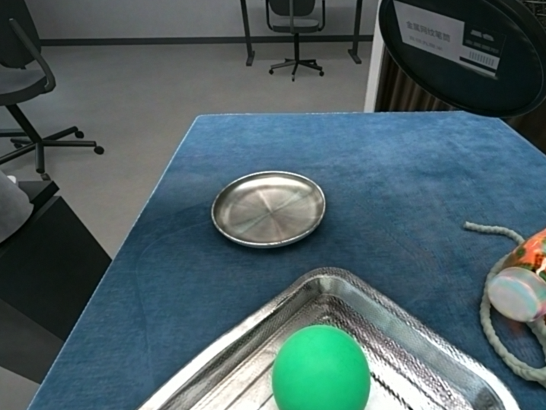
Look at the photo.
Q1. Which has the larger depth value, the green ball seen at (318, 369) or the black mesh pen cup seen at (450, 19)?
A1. the green ball

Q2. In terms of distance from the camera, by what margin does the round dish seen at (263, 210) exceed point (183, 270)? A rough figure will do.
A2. 0.06 m

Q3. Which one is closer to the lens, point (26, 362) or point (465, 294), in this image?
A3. point (465, 294)

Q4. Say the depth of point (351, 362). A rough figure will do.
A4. 0.15 m

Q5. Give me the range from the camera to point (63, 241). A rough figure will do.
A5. 0.41 m

